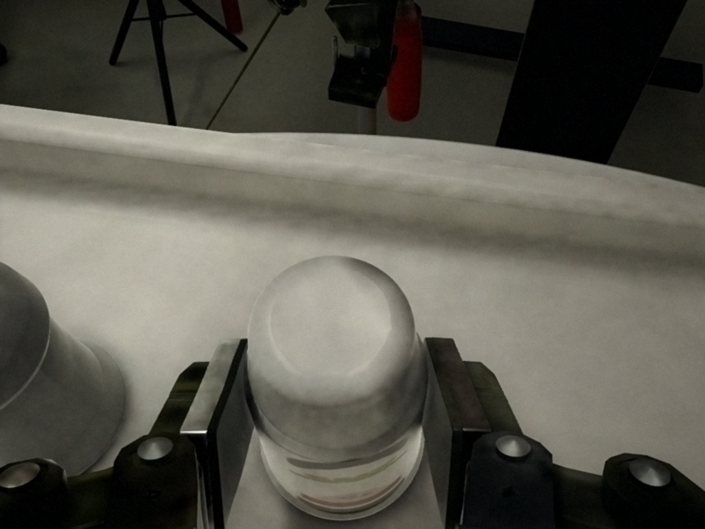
Looking through the camera, the spot at pixel (615, 136) is about 0.359 meters away.
The distance separating the spot at pixel (81, 105) and the small container at pixel (328, 452) is roughly 1.352 meters.
The distance from the camera to the small container at pixel (328, 452) is 0.114 meters.
Checking the spot at pixel (5, 60) against the spot at pixel (333, 271), the farther from the camera turns out to be the spot at pixel (5, 60).
Measured from the camera, the farther of the spot at pixel (402, 505) and the spot at pixel (81, 105) is the spot at pixel (81, 105).
